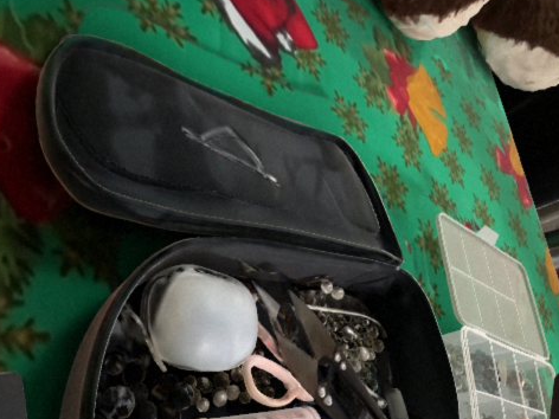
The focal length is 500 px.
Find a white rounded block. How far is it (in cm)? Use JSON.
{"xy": [187, 318], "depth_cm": 17.9}
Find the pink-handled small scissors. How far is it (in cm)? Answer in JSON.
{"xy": [291, 394], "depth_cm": 21.2}
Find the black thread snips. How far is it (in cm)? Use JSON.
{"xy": [313, 332], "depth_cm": 22.9}
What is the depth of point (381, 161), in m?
0.389
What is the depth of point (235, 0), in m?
0.327
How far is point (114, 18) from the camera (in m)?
0.250
